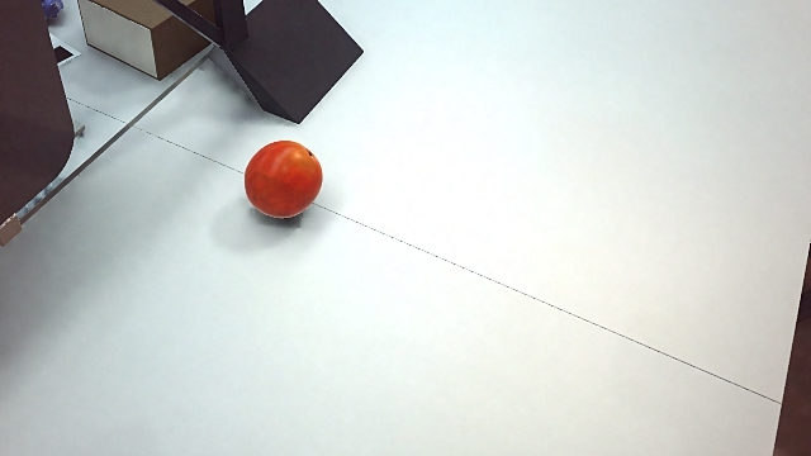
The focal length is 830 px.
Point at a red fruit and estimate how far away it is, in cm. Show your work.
Location: (288, 183)
Endpoints: (254, 207), (310, 151)
Size in pixels = √((310 - 254)² + (207 - 151)²) = 79 px
Actual size ≈ 7.6 cm
Depth = focal length · actual size / size in pixels = 830 · 7.6 / 79 = 79.8 cm
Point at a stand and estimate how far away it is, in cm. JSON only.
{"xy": [276, 41], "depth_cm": 93.3}
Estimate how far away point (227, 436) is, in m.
0.665
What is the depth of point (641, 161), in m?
0.937
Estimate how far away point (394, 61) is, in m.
1.013
